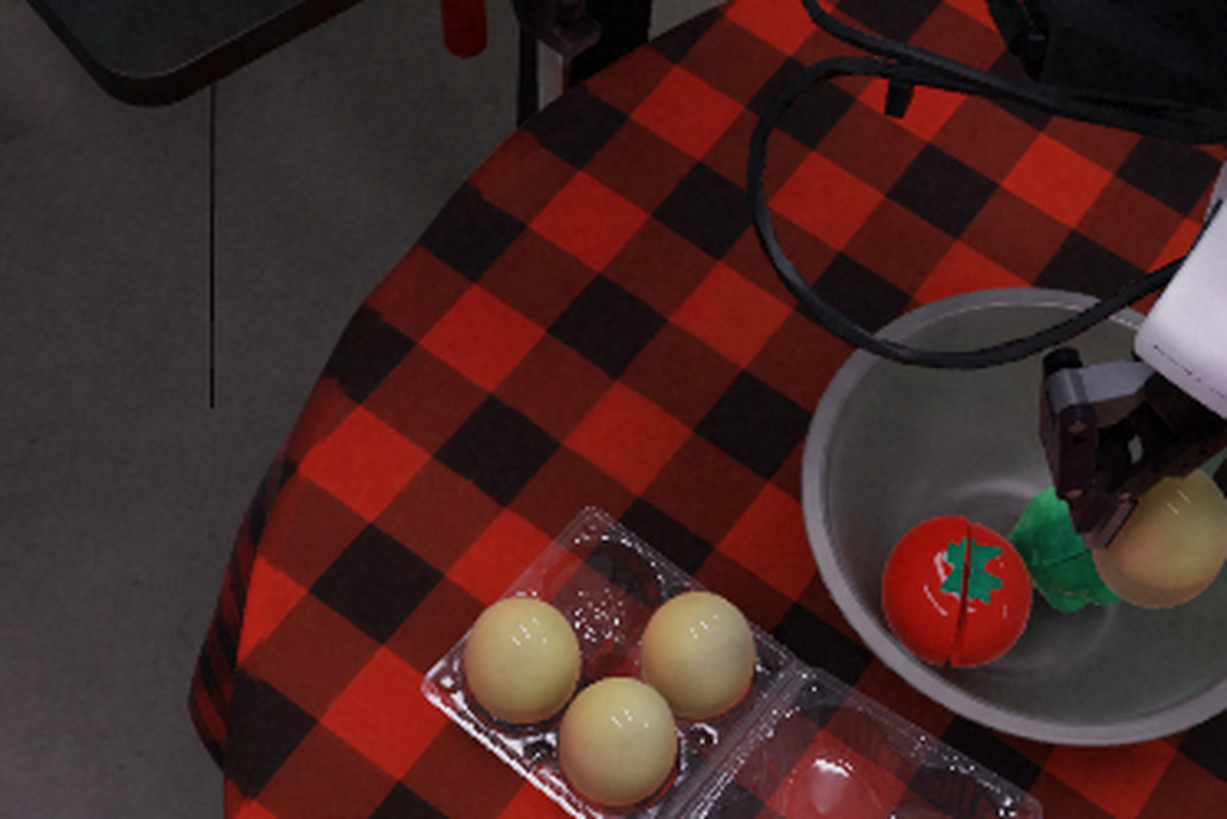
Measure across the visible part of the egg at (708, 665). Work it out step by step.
Real size: about 4.6 cm
Edges: (655, 612), (740, 697)
Apparent size = sqrt((740 - 655)^2 + (697 - 612)^2) = 120 px
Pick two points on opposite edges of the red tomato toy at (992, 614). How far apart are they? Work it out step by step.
Real size: about 5.1 cm
Edges: (986, 664), (1003, 538)
Apparent size = sqrt((1003 - 986)^2 + (664 - 538)^2) = 127 px
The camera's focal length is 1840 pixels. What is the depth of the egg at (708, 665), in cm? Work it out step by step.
Distance = focal length * real size / apparent size = 1840 * 4.6 / 120 = 70.5 cm
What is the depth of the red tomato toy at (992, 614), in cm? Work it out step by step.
Distance = focal length * real size / apparent size = 1840 * 5.1 / 127 = 73.9 cm
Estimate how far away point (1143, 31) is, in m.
0.505
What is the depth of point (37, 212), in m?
1.727
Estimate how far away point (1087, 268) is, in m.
0.849
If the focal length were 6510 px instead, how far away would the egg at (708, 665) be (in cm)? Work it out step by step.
Distance = focal length * real size / apparent size = 6510 * 4.6 / 120 = 249.5 cm
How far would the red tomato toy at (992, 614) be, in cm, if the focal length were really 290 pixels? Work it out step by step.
Distance = focal length * real size / apparent size = 290 * 5.1 / 127 = 11.6 cm
